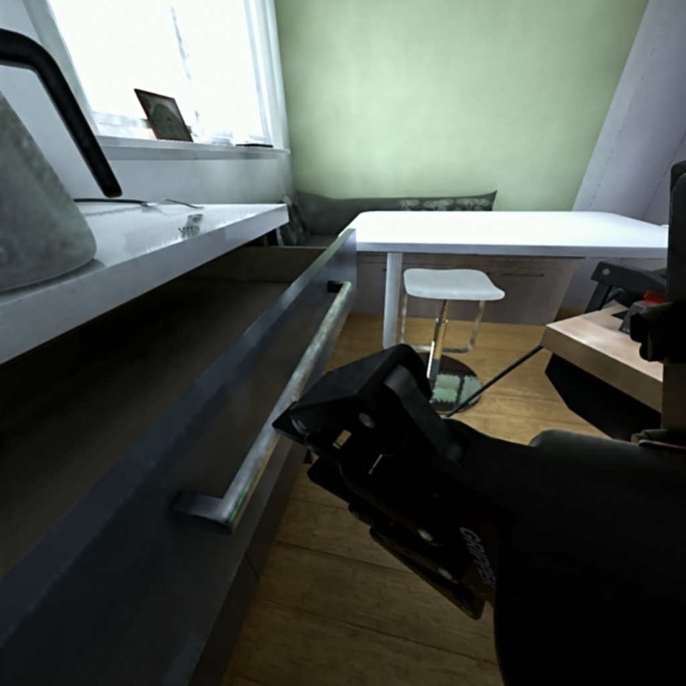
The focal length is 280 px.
<question>How far away does the stool at (443, 375) sit from the point where this was shot? (Unit: cm) Roughly is fine.</question>
<answer>151 centimetres.</answer>
<question>So how far away from us is the spot at (523, 424) in this picture? (Unit: cm) Roughly is fine.</question>
<answer>124 centimetres.</answer>
<question>Can you tell if the spot at (341, 676) is closer to the camera than the spot at (440, 519)?</question>
<answer>Nope.</answer>
<question>I'd like to know which is nearer the camera: the spot at (150, 301) or the spot at (94, 306).</question>
<answer>The spot at (94, 306).</answer>
<question>What is the depth value of the spot at (253, 658)? (Unit: cm) Roughly is fine.</question>
<answer>68 centimetres.</answer>
<question>So how far away from us is the spot at (473, 532) in this picture? (Unit: cm) Roughly is fine.</question>
<answer>8 centimetres.</answer>
